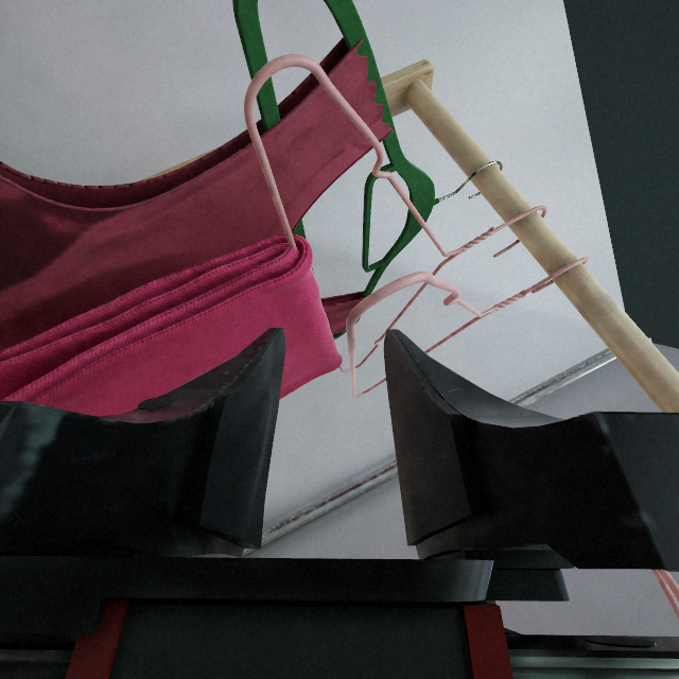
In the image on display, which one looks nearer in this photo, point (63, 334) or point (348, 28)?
point (348, 28)

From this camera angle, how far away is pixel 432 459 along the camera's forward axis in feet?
0.274

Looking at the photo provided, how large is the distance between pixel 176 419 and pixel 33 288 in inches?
8.05

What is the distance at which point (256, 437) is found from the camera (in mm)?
95

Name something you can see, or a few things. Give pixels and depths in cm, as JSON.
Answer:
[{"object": "wooden clothes rack", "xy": [603, 320], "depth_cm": 29.1}, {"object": "pink hanger", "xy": [431, 281], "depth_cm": 11.9}, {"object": "green hanger", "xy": [347, 10], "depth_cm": 16.9}]

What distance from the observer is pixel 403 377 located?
4.53 inches

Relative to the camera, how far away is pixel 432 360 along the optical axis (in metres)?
0.109

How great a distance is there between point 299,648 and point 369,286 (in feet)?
1.373

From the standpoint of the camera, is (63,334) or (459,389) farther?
(63,334)

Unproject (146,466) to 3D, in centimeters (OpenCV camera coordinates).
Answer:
(-2.8, 1.9, 5.4)

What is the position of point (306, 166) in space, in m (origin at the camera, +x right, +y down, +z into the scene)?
(-0.021, -0.110, 0.233)

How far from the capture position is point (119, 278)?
22.7cm

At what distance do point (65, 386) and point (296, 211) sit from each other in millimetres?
177

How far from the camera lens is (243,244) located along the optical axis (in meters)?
0.266

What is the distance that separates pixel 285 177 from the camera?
0.764ft

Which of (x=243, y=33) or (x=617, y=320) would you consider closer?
(x=243, y=33)

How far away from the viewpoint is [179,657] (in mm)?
26

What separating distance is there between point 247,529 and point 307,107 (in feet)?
0.670
